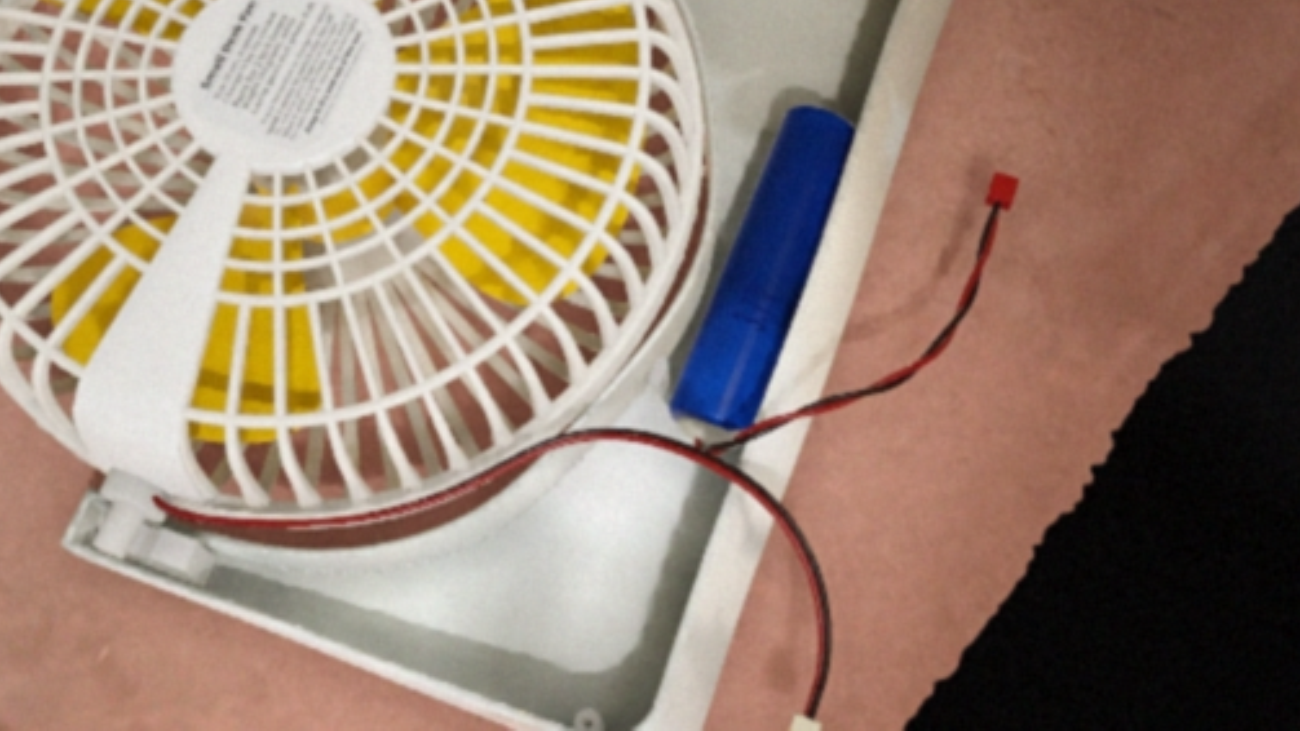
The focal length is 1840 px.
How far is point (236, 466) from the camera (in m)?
0.346
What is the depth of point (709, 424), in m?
0.375
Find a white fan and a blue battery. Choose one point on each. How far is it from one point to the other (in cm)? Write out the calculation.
White fan: at (301, 34), depth ≈ 36.5 cm
Blue battery: at (724, 331), depth ≈ 38.0 cm
Gap across the image ≈ 10.3 cm
Depth gap = 38.0 − 36.5 = 1.5 cm
Straight-line distance = √(gap across the image² + depth gap²) = √(10.3² + 1.5²) = 10.4 cm
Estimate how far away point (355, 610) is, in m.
0.378
